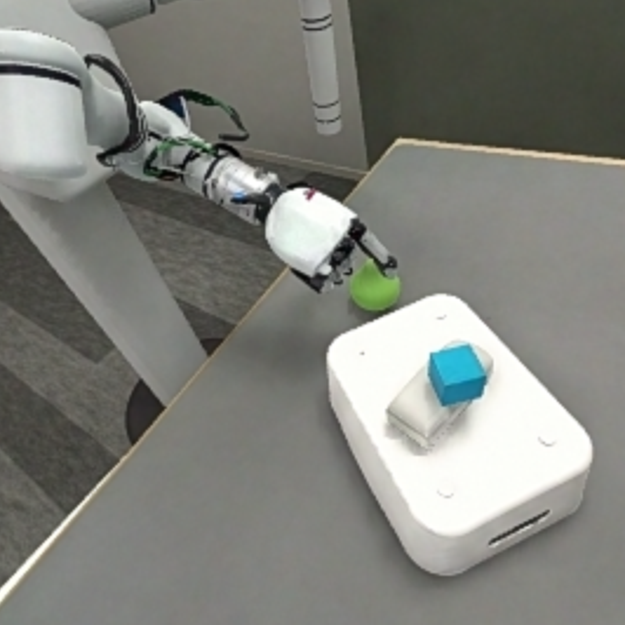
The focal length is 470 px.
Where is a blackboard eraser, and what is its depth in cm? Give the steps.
Location: (426, 431)
Edges: (404, 387), (448, 427)
Apparent span = √((448 − 404)² + (427 − 387)²) = 59 px
Real span ≈ 5.5 cm
Distance = focal length × real span ÷ apparent span = 470 × 5.5 ÷ 59 = 43.8 cm
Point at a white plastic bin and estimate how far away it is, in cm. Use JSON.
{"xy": [513, 431], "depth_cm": 44.6}
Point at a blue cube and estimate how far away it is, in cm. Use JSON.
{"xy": [459, 384], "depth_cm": 41.3}
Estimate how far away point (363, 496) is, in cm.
52.2
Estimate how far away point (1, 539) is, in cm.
142.3
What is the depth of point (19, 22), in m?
0.569
